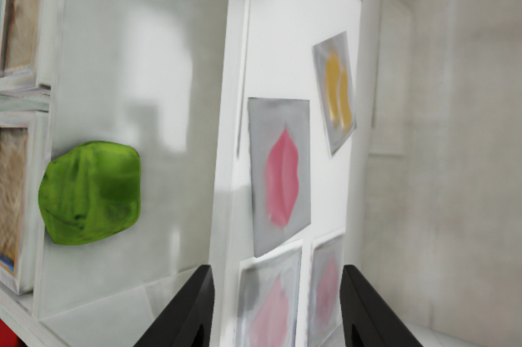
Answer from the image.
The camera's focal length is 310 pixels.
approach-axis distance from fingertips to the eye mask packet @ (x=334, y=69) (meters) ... 0.23
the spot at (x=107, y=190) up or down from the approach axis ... down
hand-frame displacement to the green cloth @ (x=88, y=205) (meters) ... 0.20 to the left / 0.13 down / 0.19 forward
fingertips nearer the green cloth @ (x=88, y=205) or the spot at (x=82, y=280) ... green cloth @ (x=88, y=205)
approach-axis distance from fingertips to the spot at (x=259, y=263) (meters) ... 0.08
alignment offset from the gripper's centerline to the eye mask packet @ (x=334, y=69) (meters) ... 0.06 to the right / 0.01 up
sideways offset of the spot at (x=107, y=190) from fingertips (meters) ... 0.19 to the left
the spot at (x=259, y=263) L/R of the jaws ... left
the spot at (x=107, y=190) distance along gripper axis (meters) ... 0.21
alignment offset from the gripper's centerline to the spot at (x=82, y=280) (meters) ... 0.23 to the left / 0.23 down
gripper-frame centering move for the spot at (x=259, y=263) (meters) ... 0.01 to the left / 0.09 down
